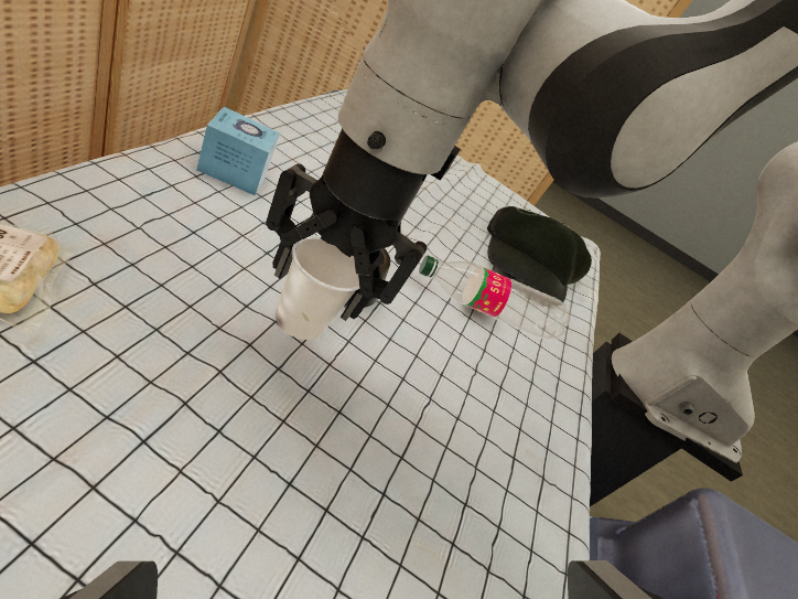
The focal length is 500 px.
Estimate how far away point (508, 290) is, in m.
0.70
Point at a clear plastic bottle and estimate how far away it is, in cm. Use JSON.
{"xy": [487, 288], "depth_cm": 69.6}
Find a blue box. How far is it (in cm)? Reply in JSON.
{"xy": [228, 132], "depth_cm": 65.1}
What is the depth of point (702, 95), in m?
0.26
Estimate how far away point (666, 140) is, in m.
0.27
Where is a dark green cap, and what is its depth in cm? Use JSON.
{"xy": [542, 248], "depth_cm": 86.7}
